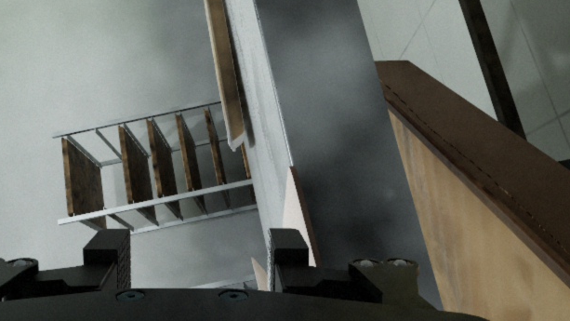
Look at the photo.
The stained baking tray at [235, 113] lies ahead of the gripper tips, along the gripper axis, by 16 inches.
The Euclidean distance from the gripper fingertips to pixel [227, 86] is 16 inches.
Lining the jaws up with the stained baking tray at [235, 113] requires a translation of 1 inch to the right and 1 inch up.
